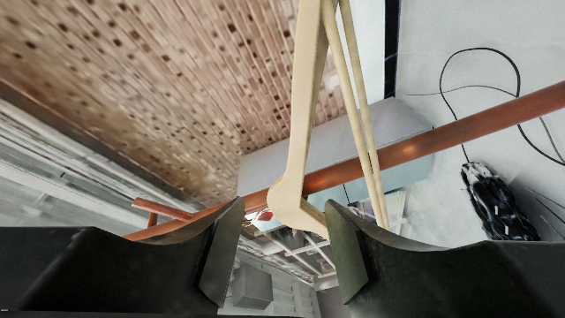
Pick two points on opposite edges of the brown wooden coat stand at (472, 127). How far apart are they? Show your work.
Real size ≈ 3.2 cm
Opposite edges: (468, 115), (476, 138)
Apparent size = √((476 − 468)² + (138 − 115)²) = 24 px
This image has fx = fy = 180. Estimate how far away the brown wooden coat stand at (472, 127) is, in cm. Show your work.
Depth = focal length × real size / apparent size = 180 × 3.2 / 24 = 24.0 cm
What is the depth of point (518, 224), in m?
0.81
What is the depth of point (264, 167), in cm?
156.5
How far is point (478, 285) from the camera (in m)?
0.04
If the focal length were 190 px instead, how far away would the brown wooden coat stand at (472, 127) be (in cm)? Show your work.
Depth = focal length × real size / apparent size = 190 × 3.2 / 24 = 25.3 cm
